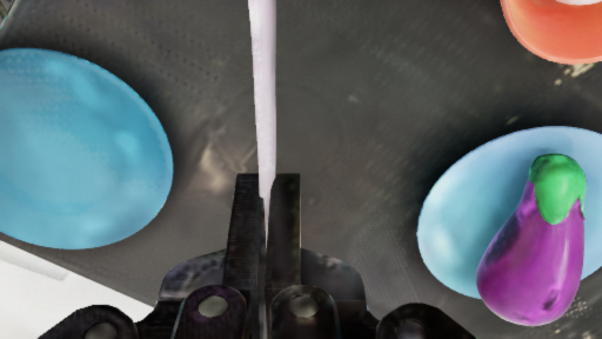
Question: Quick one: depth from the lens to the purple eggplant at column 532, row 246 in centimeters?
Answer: approx. 26.9 cm

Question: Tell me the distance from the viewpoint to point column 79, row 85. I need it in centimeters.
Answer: approx. 25.6 cm

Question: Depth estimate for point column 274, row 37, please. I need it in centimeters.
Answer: approx. 13.1 cm

